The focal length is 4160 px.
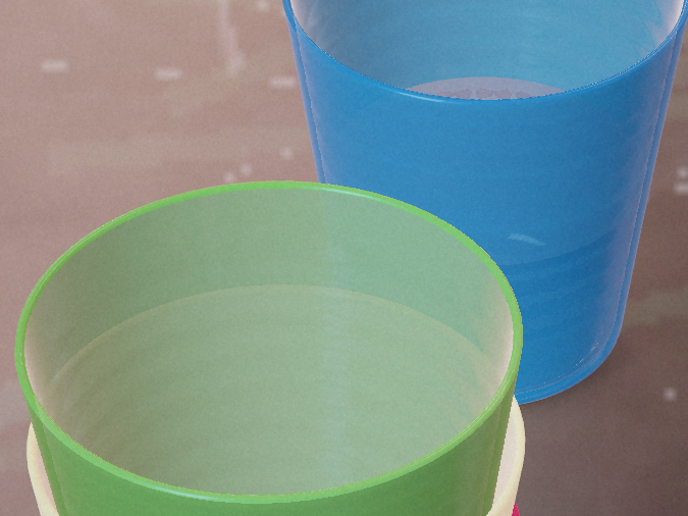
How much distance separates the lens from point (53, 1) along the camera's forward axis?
0.93 m

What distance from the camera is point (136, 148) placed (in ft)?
2.91

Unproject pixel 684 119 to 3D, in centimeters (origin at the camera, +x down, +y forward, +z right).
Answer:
(-3.0, 89.3, 7.3)

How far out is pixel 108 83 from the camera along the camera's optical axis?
35.67 inches

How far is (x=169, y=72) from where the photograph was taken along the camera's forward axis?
909 millimetres

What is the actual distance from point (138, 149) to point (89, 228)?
2.9cm

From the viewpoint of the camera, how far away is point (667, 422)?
812 millimetres

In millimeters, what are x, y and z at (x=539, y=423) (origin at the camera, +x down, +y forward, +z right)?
(32, 812, 38)

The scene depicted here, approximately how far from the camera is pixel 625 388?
2.693 ft

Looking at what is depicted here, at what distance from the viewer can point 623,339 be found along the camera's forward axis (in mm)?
833

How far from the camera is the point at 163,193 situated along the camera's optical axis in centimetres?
87.4

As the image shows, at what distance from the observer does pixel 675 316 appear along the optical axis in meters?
0.84

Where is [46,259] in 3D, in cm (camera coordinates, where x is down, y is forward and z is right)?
(0.0, 85.6, -6.1)
